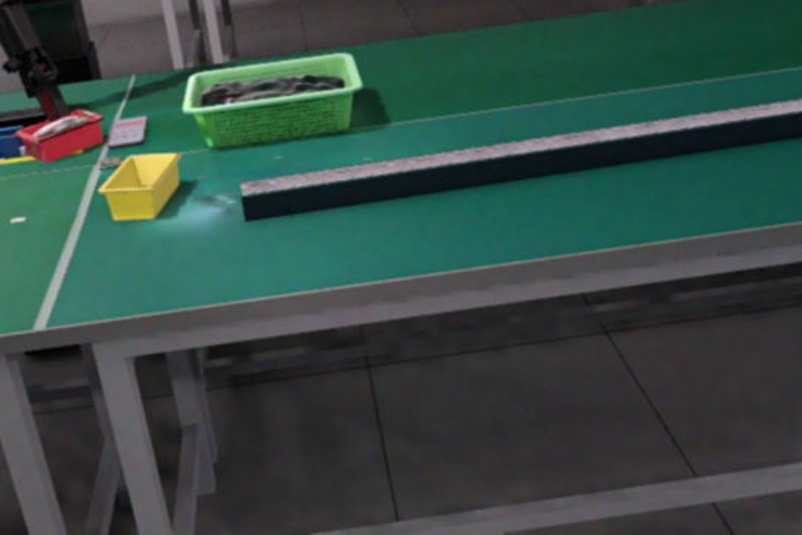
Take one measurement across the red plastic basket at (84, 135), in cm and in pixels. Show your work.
Physical span ≈ 15.1 cm
Opposite edges: (25, 149), (98, 123)
Span in pixels = √((98 - 25)² + (149 - 123)²) = 77 px
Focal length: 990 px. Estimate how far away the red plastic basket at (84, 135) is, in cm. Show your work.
Depth = focal length × physical span / span in pixels = 990 × 15.1 / 77 = 194.1 cm
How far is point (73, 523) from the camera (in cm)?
205.9
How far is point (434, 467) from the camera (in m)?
2.085
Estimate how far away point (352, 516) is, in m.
1.980
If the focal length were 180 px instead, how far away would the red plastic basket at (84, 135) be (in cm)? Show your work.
Depth = focal length × physical span / span in pixels = 180 × 15.1 / 77 = 35.3 cm
